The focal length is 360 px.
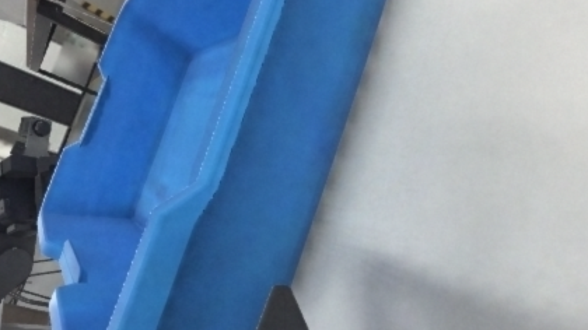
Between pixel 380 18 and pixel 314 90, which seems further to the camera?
pixel 380 18

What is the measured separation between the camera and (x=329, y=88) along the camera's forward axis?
0.153 meters

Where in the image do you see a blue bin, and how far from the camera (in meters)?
[184, 171], 0.302 meters

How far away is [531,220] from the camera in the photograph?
10.5 cm

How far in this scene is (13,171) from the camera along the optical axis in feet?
1.208

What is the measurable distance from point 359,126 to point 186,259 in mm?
96

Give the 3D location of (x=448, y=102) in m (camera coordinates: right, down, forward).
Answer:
(0.057, -0.023, 0.138)

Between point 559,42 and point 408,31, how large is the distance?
0.203 ft

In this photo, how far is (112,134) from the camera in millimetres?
359

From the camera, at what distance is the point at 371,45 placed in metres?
0.175

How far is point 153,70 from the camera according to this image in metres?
0.375

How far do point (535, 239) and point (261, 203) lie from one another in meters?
0.086

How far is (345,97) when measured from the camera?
16.1cm

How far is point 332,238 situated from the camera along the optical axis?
0.157 m

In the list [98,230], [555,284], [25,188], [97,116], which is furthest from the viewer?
[25,188]

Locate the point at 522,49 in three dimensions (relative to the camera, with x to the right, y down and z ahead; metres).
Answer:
(0.074, -0.038, 0.124)

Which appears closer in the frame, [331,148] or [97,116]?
[331,148]
